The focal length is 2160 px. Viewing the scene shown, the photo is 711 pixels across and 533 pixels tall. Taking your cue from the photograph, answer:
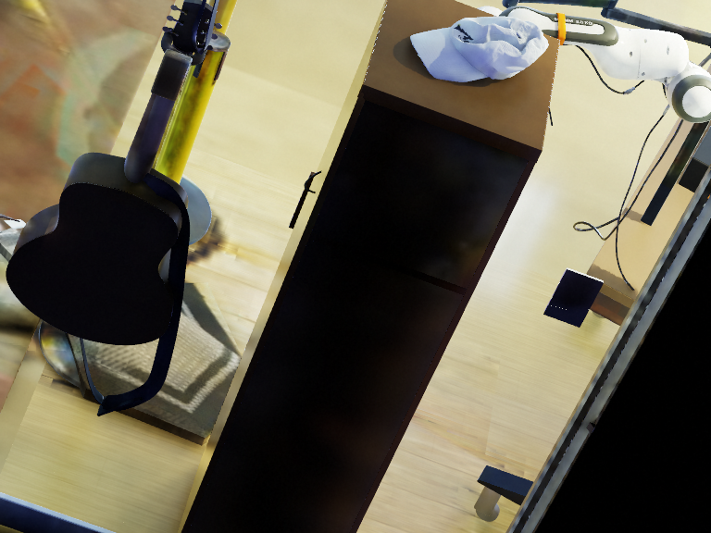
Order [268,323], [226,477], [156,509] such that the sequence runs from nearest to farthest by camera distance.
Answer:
[268,323] → [226,477] → [156,509]

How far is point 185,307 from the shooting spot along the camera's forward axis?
5678 millimetres

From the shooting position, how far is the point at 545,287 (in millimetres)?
6279

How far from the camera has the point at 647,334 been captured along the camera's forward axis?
14.029 ft

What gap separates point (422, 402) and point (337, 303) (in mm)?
1354

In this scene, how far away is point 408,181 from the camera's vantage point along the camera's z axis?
13.859ft

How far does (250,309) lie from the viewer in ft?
19.027

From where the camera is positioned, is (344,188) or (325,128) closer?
(344,188)

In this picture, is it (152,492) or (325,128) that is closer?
(152,492)

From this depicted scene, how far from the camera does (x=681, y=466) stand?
447.2cm

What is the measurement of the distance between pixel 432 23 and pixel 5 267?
1.729 m

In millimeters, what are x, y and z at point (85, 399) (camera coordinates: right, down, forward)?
(-669, 329, 5361)

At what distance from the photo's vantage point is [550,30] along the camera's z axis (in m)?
4.564

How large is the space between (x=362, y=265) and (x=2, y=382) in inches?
51.70

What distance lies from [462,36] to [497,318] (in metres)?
1.969

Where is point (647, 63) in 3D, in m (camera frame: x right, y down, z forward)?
(0.624, -0.434, 4.621)

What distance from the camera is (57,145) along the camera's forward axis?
6033 mm
